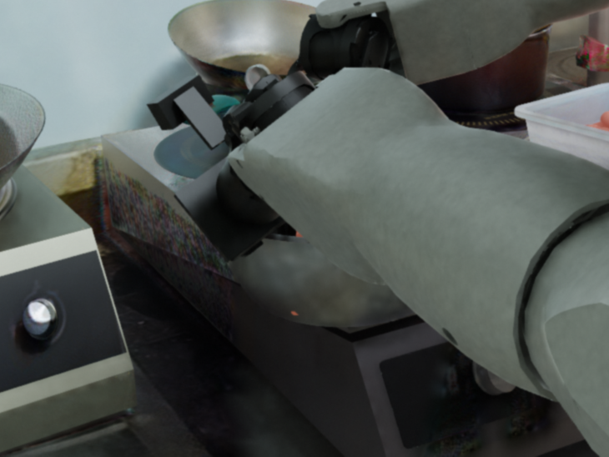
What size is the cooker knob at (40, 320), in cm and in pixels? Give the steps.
True size ~ 4.2 cm
Edge pixels: (40, 297), (40, 340)
Size in pixels = 340 - 297 = 43 px
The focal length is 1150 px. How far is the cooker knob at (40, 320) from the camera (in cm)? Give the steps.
Depth = focal length * true size / size in pixels = 1150 * 4.2 / 43 = 112.3 cm
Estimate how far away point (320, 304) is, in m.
0.949
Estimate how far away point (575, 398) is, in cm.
41.1
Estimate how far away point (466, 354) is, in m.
0.520
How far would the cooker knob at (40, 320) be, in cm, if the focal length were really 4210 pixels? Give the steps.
Depth = focal length * true size / size in pixels = 4210 * 4.2 / 43 = 411.2 cm
